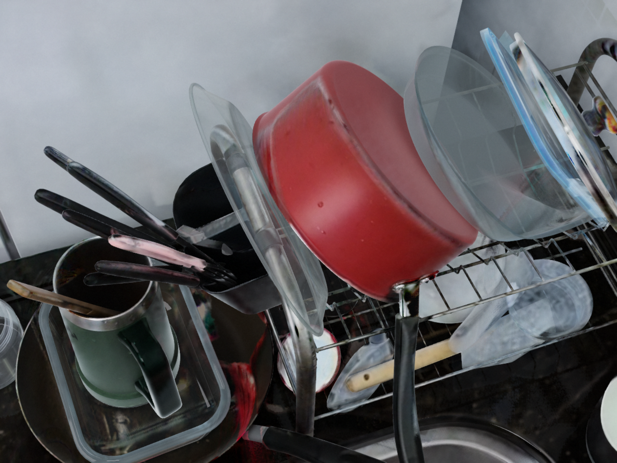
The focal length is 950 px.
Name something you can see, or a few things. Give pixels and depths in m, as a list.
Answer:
- red pan (348, 194): 0.690 m
- wooden utensil (102, 313): 0.826 m
- black handled knives (180, 276): 0.740 m
- large clear lid (268, 227): 0.669 m
- metal dish rack (304, 364): 0.740 m
- glass pan lid (578, 142): 0.733 m

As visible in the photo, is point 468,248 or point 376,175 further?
point 468,248

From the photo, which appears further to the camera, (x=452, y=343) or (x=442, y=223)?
(x=452, y=343)

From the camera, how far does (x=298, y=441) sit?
33.22 inches

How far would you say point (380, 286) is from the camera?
2.410ft

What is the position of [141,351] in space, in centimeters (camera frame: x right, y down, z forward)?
(-14.2, 10.2, 80.6)

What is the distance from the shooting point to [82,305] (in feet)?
2.593

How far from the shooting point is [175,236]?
2.498 ft

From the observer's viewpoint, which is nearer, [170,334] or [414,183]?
[414,183]

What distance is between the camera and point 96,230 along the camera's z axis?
72.4cm

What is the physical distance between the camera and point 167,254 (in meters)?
0.744

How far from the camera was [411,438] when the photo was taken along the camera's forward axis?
75.2 centimetres

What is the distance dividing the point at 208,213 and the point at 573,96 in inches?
15.82

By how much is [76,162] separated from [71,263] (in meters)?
0.135

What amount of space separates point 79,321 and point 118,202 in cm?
12.2

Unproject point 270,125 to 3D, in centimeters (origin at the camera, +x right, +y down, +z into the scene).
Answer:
(-3.0, -8.3, 74.3)

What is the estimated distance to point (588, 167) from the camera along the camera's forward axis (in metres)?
0.734

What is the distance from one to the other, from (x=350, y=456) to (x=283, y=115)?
11.83 inches
